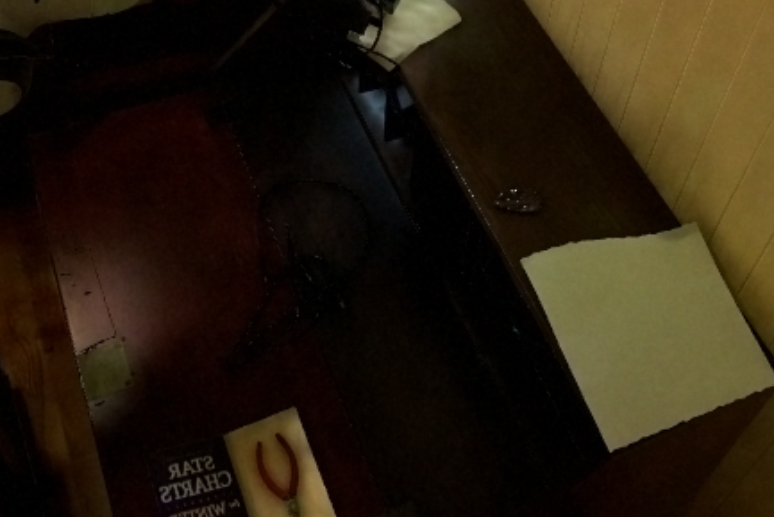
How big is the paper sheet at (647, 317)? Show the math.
Actual size ~ 27.3 cm
Opposite edges: (611, 238), (693, 416)
Size in the image = sqrt((693 - 611)**2 + (416 - 238)**2) = 196 px
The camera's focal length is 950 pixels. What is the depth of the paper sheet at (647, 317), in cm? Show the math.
Distance = focal length * actual size / size in the image = 950 * 27.3 / 196 = 132.3 cm
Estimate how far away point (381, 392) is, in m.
1.425
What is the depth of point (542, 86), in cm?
152.2
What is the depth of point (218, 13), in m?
2.175
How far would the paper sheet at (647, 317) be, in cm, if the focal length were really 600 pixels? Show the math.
Distance = focal length * actual size / size in the image = 600 * 27.3 / 196 = 83.6 cm
